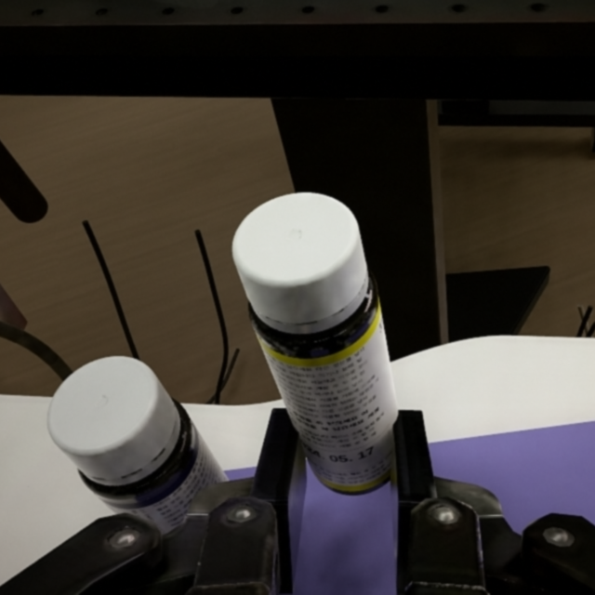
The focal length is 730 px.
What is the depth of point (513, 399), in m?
0.215
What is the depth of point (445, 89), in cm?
30.3
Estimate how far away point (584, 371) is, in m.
0.218
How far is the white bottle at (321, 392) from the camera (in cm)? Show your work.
True span: about 2.2 cm
Edges: (284, 403), (391, 372)
Span in the image = sqrt((391 - 284)^2 + (403 - 372)^2) = 111 px
Distance = focal length * true span / span in the image = 730 * 2.2 / 111 = 14.5 cm
